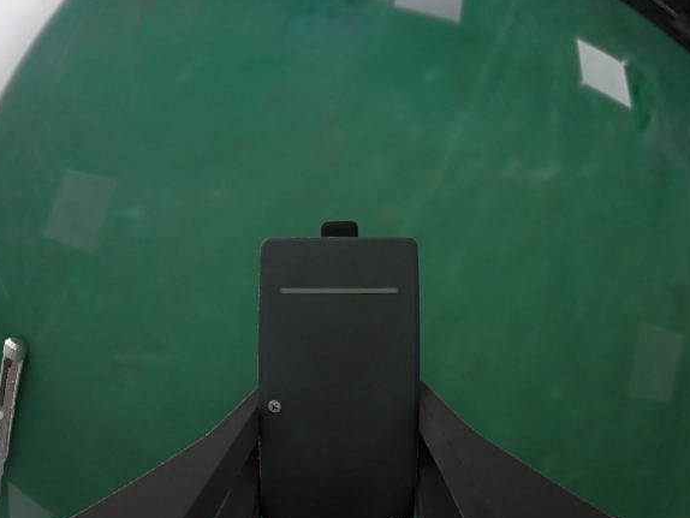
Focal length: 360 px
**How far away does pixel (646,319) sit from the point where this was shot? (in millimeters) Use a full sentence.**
The estimated depth of pixel (646,319) from the camera is 170mm.

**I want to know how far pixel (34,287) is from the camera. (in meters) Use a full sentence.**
From the lens, pixel (34,287) is about 0.168m away.

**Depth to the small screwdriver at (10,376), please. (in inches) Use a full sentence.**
The estimated depth of the small screwdriver at (10,376) from the camera is 5.7in.

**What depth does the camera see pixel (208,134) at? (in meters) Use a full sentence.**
The camera sees pixel (208,134) at a depth of 0.185m.

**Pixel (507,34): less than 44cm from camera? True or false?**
True

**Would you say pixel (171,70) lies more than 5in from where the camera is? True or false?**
True

